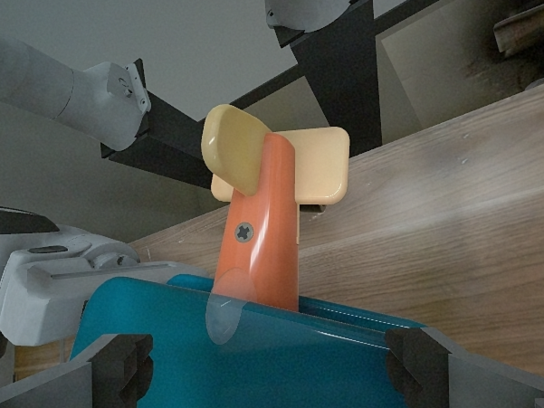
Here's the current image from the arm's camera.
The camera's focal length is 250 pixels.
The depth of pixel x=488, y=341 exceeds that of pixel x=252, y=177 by 0.12 meters.
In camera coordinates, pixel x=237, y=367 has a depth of 0.13 meters.
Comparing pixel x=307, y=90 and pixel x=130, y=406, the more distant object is pixel x=307, y=90.
